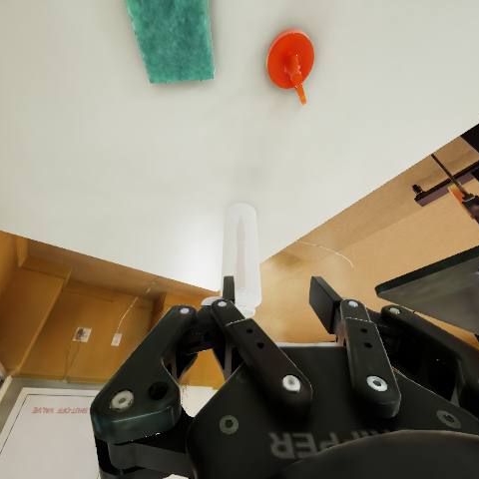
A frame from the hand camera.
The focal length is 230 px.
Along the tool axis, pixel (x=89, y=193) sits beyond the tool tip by 20.5 centimeters.
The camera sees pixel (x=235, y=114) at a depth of 25.3 centimeters.
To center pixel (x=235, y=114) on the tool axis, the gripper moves 2.2 centimeters left and 14.8 centimeters up.
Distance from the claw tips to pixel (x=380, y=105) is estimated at 23.3 centimeters.
